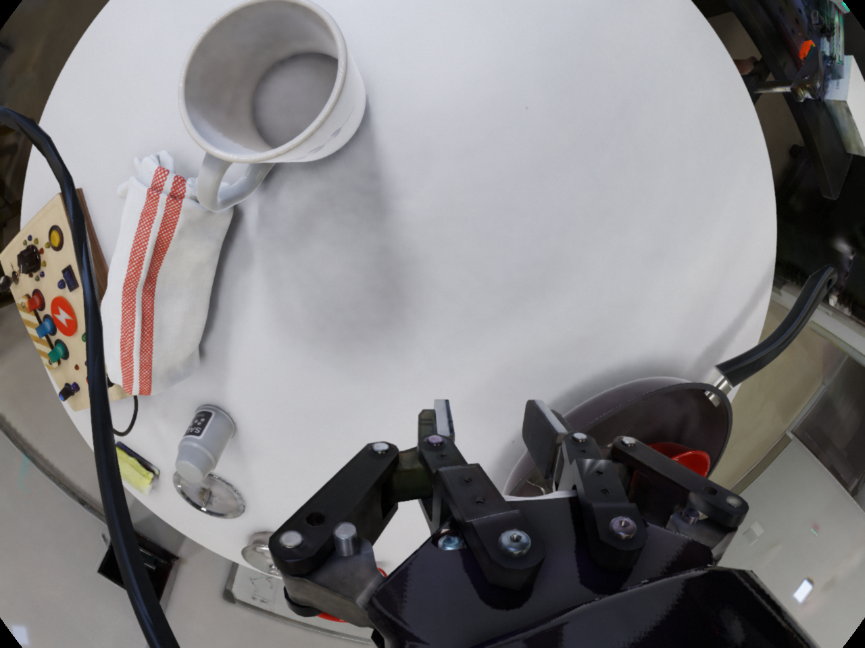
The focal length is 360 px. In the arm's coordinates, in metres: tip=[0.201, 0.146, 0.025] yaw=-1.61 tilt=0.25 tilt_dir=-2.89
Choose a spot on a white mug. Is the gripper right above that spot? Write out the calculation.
White mug: at (258, 51)
Going straight down, the gripper lands at: (449, 312)
Offset right in the image ≈ -0.128 m
Offset up in the image ≈ 0.183 m
Image right, in the arm's axes = (cos(yaw), sin(yaw)) = (cos(-1.61), sin(-1.61)) = (-0.039, -0.999)
Image up, in the arm's axes = (-sin(yaw), cos(yaw)) = (0.999, -0.039)
Move = offset right × image right + offset up × image up = -0.128 × (-0.039, -0.999) + 0.183 × (0.999, -0.039) = (0.188, 0.121) m
Target = tip + move = (0.201, 0.146) + (0.188, 0.121) = (0.389, 0.267) m
Length of the move = √(0.188² + 0.121²) = 0.224 m
Lined up (within 0.02 m)? 0.224 ≥ 0.02, so no
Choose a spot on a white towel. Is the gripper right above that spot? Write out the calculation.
White towel: at (176, 276)
Going straight down, the gripper lands at: (449, 312)
Offset right in the image ≈ -0.190 m
Offset up in the image ≈ 0.047 m
Image right, in the arm's axes = (cos(yaw), sin(yaw)) = (cos(-1.61), sin(-1.61)) = (-0.039, -0.999)
Image up, in the arm's axes = (-sin(yaw), cos(yaw)) = (0.999, -0.039)
Move = offset right × image right + offset up × image up = -0.190 × (-0.039, -0.999) + 0.047 × (0.999, -0.039) = (0.054, 0.188) m
Target = tip + move = (0.201, 0.146) + (0.054, 0.188) = (0.255, 0.334) m
Length of the move = √(0.054² + 0.188²) = 0.196 m
Lined up (within 0.02 m)? 0.196 ≥ 0.02, so no
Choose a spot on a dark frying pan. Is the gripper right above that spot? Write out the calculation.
Dark frying pan: at (670, 409)
Going straight down, the gripper lands at: (449, 312)
Offset right in the image ≈ 0.275 m
Offset up in the image ≈ -0.116 m
Image right, in the arm's axes = (cos(yaw), sin(yaw)) = (cos(-1.61), sin(-1.61)) = (-0.039, -0.999)
Image up, in the arm's axes = (-sin(yaw), cos(yaw)) = (0.999, -0.039)
Move = offset right × image right + offset up × image up = 0.275 × (-0.039, -0.999) + (-0.116) × (0.999, -0.039) = (-0.127, -0.270) m
Target = tip + move = (0.201, 0.146) + (-0.127, -0.270) = (0.074, -0.124) m
Length of the move = √((-0.127)² + (-0.270)²) = 0.298 m
Lined up (within 0.02 m)? 0.298 ≥ 0.02, so no
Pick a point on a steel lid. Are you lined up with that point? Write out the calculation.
Steel lid: at (209, 503)
Going straight down, the gripper lands at: (449, 312)
Offset right in the image ≈ -0.280 m
Offset up in the image ≈ -0.258 m
Image right, in the arm's axes = (cos(yaw), sin(yaw)) = (cos(-1.61), sin(-1.61)) = (-0.039, -0.999)
Image up, in the arm's axes = (-sin(yaw), cos(yaw)) = (0.999, -0.039)
Move = offset right × image right + offset up × image up = -0.280 × (-0.039, -0.999) + (-0.258) × (0.999, -0.039) = (-0.247, 0.290) m
Target = tip + move = (0.201, 0.146) + (-0.247, 0.290) = (-0.046, 0.436) m
Length of the move = √((-0.247)² + 0.290²) = 0.381 m
Lined up (within 0.02 m)? 0.381 ≥ 0.02, so no
